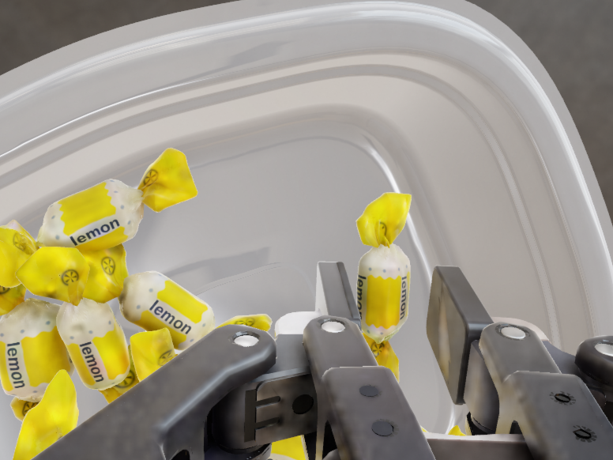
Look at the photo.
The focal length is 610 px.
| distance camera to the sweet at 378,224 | 6.7 inches. |
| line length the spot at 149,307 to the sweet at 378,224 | 2.6 inches. |
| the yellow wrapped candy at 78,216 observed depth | 5.8 inches. |
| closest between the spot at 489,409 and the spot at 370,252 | The spot at 489,409. |
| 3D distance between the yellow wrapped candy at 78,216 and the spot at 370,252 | 3.1 inches. |
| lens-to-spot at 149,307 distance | 6.2 inches. |
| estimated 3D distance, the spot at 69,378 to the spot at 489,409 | 3.8 inches. |
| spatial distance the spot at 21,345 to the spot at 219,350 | 2.6 inches. |
